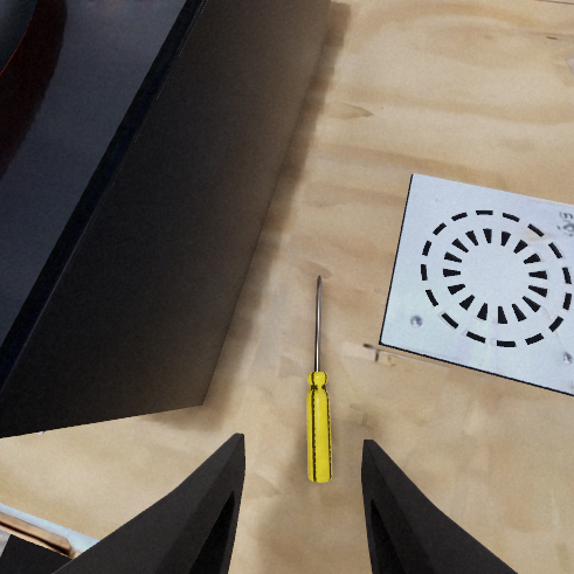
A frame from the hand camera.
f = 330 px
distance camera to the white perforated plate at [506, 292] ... 25cm.
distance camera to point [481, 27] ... 34cm.
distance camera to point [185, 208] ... 14cm.
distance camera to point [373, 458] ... 8cm.
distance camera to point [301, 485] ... 23cm.
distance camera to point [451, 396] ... 24cm.
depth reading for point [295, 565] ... 21cm.
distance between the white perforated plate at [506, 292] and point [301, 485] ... 21cm.
